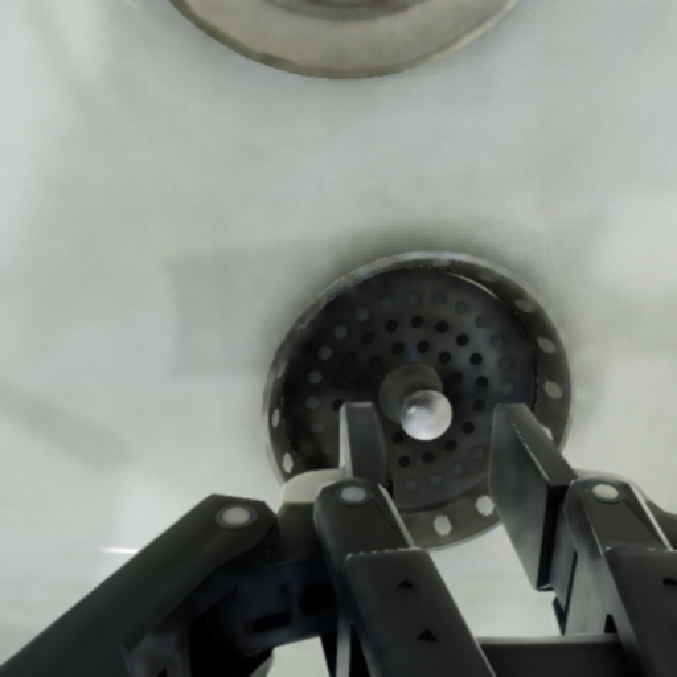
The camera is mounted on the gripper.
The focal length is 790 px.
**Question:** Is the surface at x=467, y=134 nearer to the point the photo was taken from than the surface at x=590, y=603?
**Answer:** no

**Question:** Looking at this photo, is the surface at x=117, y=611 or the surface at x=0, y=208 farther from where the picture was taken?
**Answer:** the surface at x=0, y=208

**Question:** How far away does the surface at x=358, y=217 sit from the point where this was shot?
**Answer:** approximately 210mm

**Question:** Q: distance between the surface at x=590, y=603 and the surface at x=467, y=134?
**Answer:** approximately 129mm

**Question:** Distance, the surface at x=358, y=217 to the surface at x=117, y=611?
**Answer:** approximately 135mm

